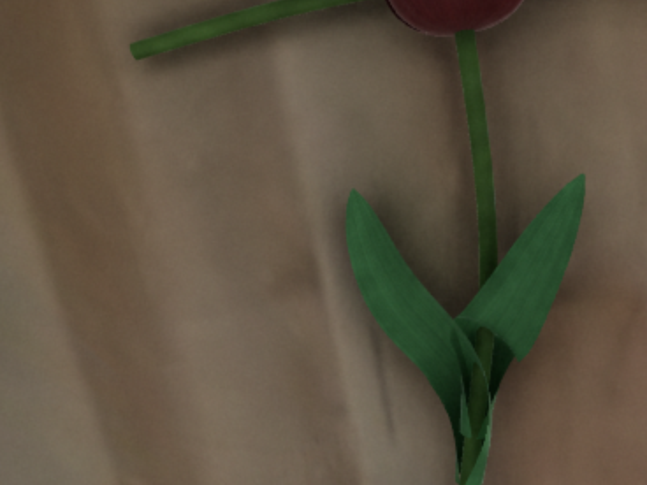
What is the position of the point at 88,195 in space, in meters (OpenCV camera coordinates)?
(-0.064, -0.013, 0.205)

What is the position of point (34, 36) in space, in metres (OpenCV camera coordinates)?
(-0.077, -0.056, 0.200)

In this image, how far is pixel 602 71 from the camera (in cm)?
17.3

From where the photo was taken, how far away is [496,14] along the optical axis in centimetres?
14.7

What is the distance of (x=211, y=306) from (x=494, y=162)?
0.295ft

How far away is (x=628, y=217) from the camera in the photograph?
0.586 feet

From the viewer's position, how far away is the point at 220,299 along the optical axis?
20.4cm

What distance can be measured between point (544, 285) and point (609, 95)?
0.058 metres

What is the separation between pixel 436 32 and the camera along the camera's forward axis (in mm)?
154

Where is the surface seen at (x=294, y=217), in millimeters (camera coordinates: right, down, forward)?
(-7, -7, 195)

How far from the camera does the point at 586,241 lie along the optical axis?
0.596 ft

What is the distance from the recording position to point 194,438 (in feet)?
0.698

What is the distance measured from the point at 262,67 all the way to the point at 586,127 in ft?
0.289

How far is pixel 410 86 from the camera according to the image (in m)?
0.183

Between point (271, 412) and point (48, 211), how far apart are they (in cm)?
8.5

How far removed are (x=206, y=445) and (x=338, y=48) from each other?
121 mm

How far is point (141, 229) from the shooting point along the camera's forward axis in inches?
8.03
